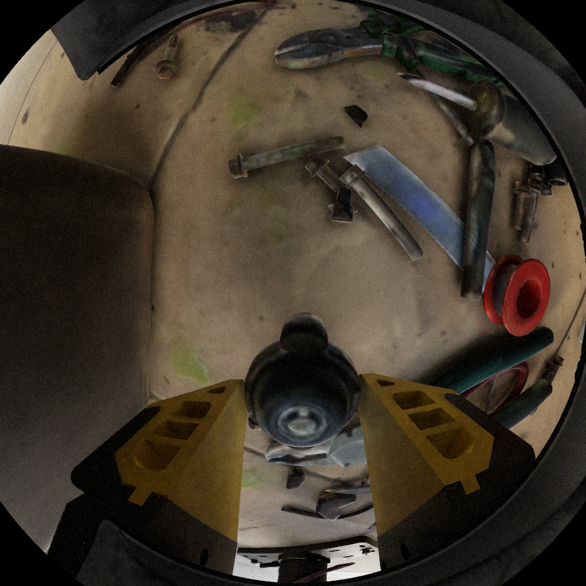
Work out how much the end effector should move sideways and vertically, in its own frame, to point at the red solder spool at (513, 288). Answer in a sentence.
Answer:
To center the red solder spool at (513, 288) on the tool axis, the gripper moves 10.3 cm to the right and 3.9 cm up.
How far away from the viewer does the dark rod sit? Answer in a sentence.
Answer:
The dark rod sits about 8.4 cm away.
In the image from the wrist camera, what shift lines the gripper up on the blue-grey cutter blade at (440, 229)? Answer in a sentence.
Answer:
Shift it 6.7 cm to the right and 5.8 cm up.
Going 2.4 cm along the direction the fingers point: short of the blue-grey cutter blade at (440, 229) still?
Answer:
Yes.
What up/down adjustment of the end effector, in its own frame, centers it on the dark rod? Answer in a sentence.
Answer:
Jog 8.0 cm up.
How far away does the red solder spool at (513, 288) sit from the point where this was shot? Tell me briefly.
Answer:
Somewhere near 8.6 cm.
